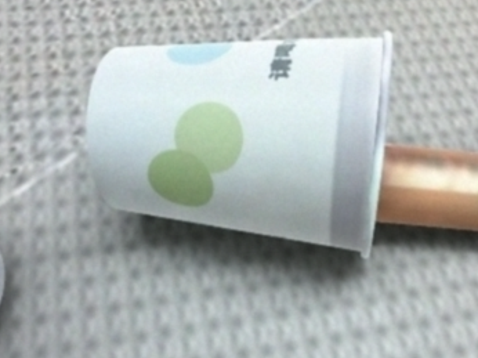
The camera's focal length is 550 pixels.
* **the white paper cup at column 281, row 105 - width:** 5.6 centimetres
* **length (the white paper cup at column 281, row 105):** 8.7 centimetres
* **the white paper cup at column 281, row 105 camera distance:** 15.0 centimetres
